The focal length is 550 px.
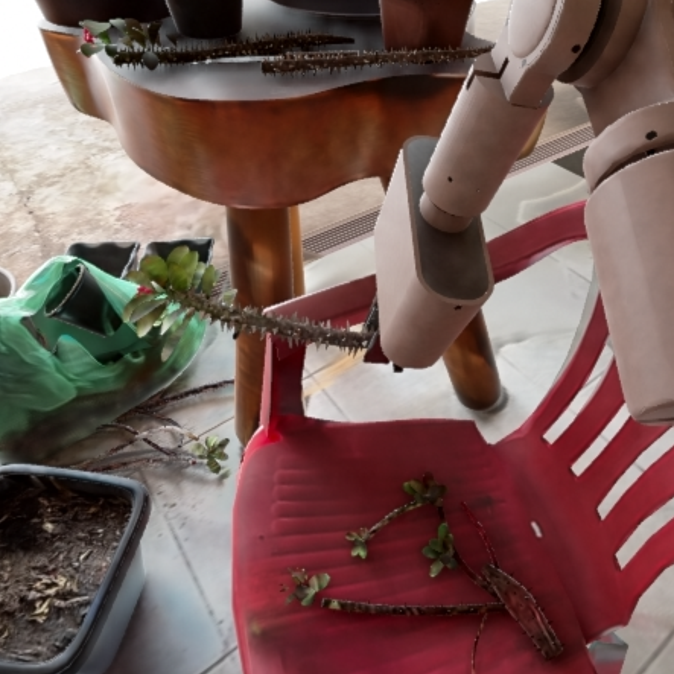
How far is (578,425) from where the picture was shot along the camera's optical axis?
2.170 feet

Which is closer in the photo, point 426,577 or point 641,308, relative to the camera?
point 641,308

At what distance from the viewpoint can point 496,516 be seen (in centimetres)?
72.1

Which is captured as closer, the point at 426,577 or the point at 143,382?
the point at 426,577

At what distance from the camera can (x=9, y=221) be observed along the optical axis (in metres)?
1.978

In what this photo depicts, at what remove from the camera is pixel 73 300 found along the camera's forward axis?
117.9cm

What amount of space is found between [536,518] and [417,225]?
1.691 ft

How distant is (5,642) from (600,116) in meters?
0.967

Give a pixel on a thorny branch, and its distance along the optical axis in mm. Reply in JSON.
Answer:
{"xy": [181, 273], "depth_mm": 516}

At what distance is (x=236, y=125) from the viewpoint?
65.0 cm

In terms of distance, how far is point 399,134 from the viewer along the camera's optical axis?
72.3cm

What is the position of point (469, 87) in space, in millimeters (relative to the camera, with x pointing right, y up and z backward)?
(72, 135, -286)

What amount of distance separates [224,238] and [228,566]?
1102 mm

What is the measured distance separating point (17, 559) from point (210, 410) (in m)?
0.500

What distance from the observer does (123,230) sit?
75.08 inches

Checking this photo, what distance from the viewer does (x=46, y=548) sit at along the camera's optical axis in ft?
2.978

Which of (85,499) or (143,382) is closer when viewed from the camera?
(85,499)

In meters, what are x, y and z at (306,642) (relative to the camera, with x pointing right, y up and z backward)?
(-0.030, -0.318, -0.596)
